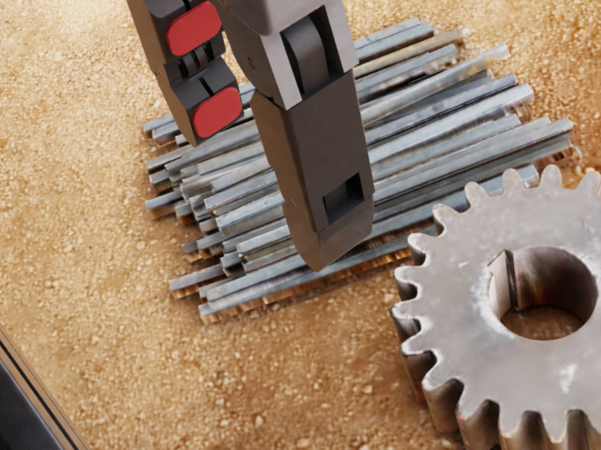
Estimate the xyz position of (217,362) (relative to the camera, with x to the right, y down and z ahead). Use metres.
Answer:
(-0.059, 0.099, 0.649)

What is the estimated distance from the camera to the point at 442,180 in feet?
2.109

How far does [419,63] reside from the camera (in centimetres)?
71.8

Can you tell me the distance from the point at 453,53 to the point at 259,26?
38.6 centimetres

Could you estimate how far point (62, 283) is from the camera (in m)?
0.723

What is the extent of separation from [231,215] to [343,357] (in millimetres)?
135

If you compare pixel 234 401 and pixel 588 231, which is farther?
pixel 234 401

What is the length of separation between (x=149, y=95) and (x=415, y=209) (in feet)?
0.956

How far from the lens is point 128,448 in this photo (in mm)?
630

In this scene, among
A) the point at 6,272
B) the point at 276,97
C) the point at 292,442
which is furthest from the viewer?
the point at 6,272

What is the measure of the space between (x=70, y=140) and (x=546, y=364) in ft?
1.574

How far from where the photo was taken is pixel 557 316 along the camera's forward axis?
0.601 m

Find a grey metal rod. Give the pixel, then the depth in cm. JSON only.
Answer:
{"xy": [444, 174], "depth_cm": 64.2}

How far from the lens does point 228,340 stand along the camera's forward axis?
0.656 metres

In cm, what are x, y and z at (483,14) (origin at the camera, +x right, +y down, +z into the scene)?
(15.3, -17.7, 75.8)

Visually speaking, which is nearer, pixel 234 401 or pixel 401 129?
pixel 234 401

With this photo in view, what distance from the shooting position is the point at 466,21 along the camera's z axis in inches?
29.86

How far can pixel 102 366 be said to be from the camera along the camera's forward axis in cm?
67.2
